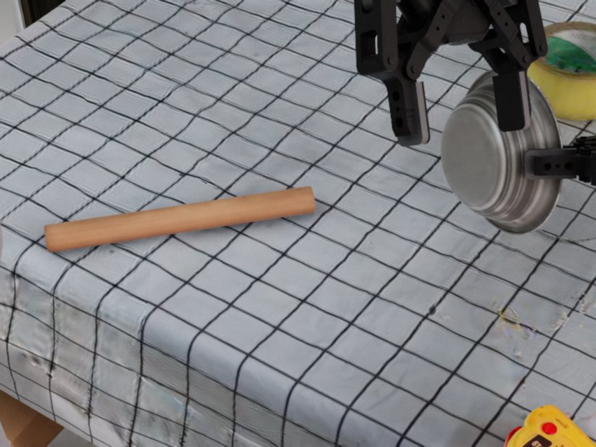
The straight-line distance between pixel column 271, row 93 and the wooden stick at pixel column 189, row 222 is 9 inches.
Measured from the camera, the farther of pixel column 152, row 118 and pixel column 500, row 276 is pixel column 152, row 118.
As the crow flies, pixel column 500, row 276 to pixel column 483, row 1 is 13 inches.
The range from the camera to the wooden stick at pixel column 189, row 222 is 40 inches.
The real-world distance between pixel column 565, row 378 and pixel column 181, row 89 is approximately 20 inches.
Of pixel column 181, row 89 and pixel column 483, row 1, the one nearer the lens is pixel column 483, row 1.
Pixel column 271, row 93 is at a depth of 47 inches.
